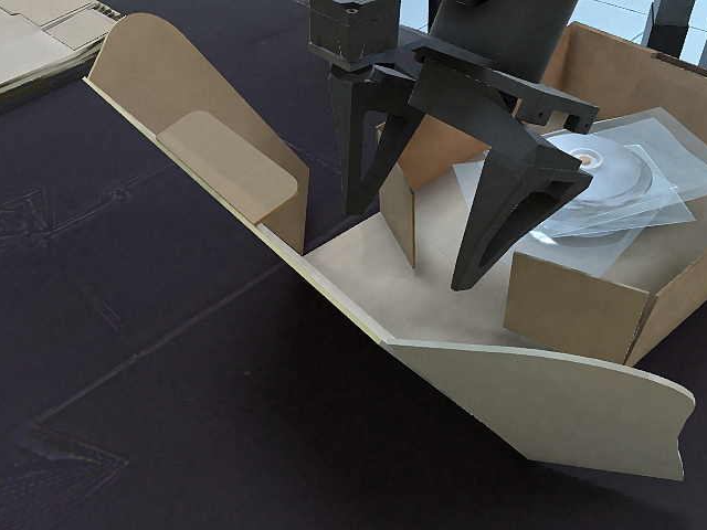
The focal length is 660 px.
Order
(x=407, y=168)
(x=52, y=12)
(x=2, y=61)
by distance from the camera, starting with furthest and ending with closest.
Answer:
1. (x=52, y=12)
2. (x=2, y=61)
3. (x=407, y=168)

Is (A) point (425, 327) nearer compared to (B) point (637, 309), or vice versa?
(B) point (637, 309)

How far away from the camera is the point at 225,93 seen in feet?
1.29

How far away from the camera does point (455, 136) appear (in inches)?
19.69

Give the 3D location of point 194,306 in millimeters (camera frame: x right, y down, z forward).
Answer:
(-105, 27, 435)

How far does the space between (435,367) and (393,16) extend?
13.2cm

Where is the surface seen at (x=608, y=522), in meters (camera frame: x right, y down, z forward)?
(0.122, 0.124, 0.321)

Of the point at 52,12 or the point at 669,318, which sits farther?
the point at 52,12

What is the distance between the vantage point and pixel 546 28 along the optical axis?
0.28m

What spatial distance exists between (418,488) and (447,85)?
19.8 cm

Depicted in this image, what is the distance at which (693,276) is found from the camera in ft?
1.14

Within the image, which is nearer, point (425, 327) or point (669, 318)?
point (669, 318)

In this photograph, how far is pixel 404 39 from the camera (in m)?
0.26

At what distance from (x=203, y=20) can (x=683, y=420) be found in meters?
0.69

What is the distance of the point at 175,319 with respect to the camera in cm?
42.8

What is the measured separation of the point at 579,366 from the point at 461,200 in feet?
1.12

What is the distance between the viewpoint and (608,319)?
34.7cm

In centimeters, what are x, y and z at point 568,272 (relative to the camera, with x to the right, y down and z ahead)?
(11.0, 0.4, 34.1)

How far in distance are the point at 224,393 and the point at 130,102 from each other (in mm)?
172

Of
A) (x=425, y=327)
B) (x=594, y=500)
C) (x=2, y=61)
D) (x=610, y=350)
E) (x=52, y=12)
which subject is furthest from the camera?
(x=52, y=12)

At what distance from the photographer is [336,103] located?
1.111 feet

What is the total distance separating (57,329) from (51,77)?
13.16 inches

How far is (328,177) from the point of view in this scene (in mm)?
526
